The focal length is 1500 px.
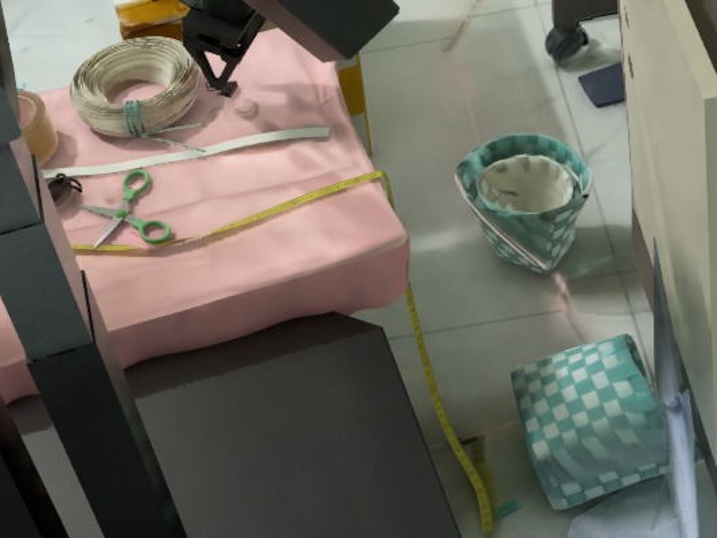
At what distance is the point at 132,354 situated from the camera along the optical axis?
1.505 meters

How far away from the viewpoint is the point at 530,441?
1.562 m

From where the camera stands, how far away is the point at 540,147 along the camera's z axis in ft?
6.120

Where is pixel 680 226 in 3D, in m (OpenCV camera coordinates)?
(0.295, -0.039, 1.372)

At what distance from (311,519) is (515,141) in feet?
2.279

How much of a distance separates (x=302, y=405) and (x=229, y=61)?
41.1 centimetres

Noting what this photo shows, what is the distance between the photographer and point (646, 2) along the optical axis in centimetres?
132.2

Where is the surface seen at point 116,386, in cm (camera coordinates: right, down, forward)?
(-17.6, 8.6, 109.2)

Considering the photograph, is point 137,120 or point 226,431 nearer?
point 226,431

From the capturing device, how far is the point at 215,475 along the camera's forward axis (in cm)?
139.6

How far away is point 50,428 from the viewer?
147.0cm

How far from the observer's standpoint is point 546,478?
61.53 inches

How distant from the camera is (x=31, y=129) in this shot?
165.2 centimetres

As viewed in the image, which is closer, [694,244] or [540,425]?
[694,244]

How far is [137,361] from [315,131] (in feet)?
1.069

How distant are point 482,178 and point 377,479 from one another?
58.0 cm

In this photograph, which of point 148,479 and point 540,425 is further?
point 540,425
